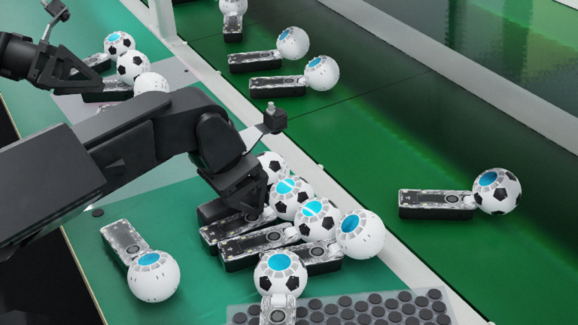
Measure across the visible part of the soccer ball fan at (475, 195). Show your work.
Actual span ≈ 17.0 cm
Edges: (398, 211), (520, 186)
Span in the image = √((520 - 398)² + (211 - 186)²) = 125 px
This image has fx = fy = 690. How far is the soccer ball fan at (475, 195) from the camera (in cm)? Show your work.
Distance = focal length × actual span / span in the image = 690 × 17.0 / 125 = 93.8 cm
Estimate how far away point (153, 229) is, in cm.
101.2
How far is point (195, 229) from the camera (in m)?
1.005
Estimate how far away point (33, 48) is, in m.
1.049
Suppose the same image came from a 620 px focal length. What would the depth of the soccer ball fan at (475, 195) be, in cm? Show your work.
Distance = focal length × actual span / span in the image = 620 × 17.0 / 125 = 84.3 cm
